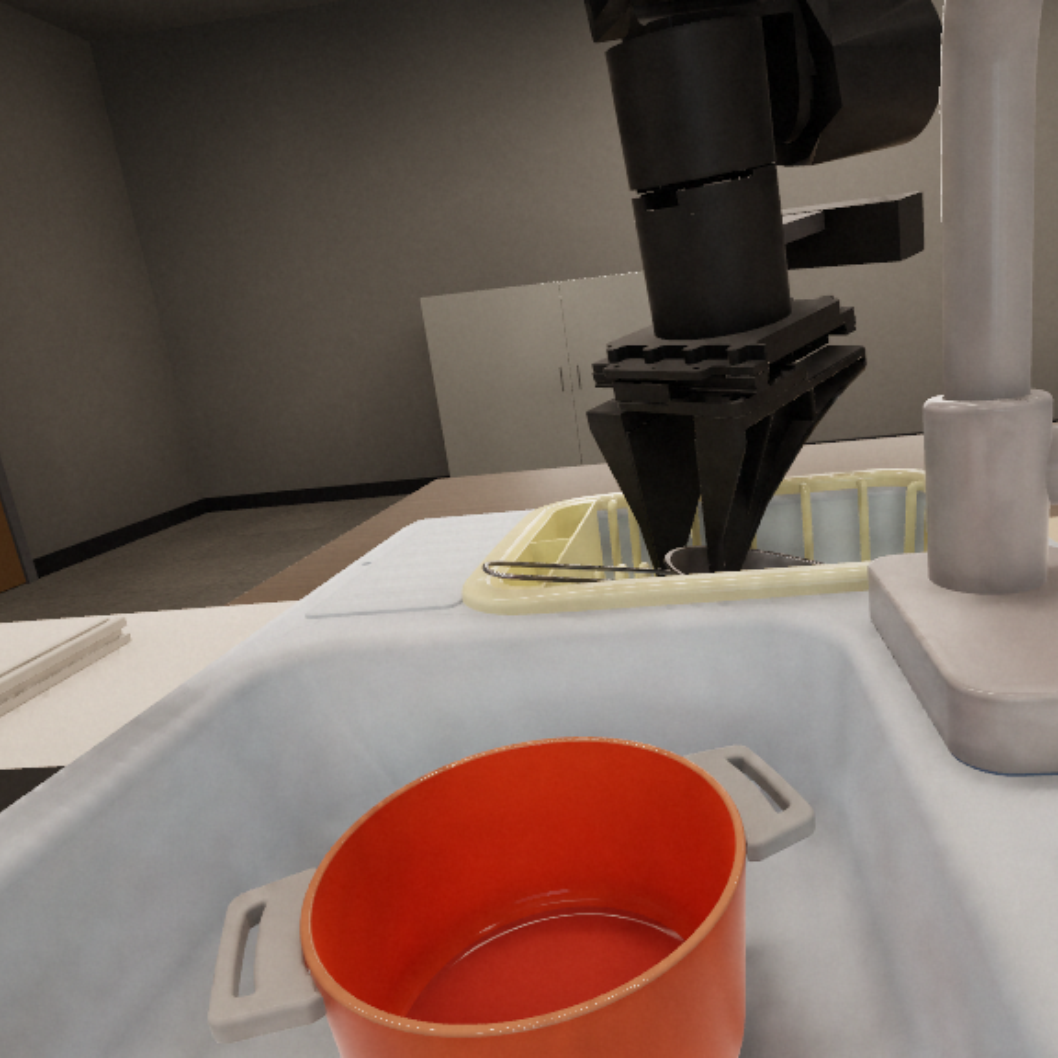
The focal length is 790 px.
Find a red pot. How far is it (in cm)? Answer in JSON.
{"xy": [618, 897], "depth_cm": 20.6}
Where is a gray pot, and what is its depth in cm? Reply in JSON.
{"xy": [693, 559], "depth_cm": 33.5}
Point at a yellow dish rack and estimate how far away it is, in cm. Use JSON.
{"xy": [544, 542], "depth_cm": 31.7}
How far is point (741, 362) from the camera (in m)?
0.281
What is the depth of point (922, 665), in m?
0.161
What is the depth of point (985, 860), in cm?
12.1
